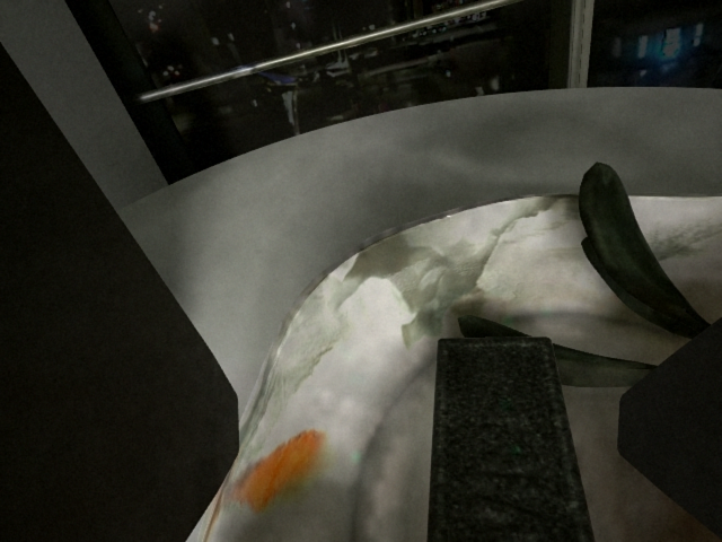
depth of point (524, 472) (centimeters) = 15
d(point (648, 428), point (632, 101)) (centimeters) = 45
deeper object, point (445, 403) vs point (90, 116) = point (90, 116)
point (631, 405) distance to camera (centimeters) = 8
